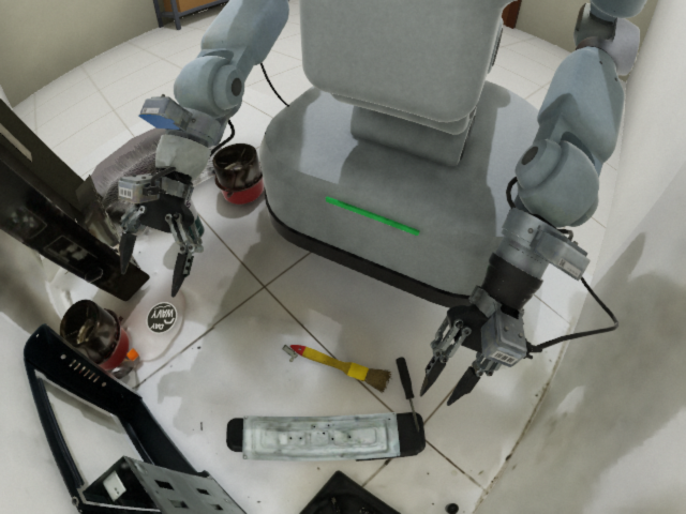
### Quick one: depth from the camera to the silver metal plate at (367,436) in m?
Close to 0.525 m.

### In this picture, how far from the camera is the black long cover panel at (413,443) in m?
The depth is 0.520 m.

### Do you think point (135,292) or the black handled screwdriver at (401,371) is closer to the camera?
The black handled screwdriver at (401,371) is nearer the lens.

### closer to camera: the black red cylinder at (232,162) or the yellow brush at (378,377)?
The yellow brush is closer to the camera.

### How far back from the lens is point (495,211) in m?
Depth: 0.482 m.

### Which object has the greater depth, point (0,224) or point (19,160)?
point (19,160)

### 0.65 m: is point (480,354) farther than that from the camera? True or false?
false

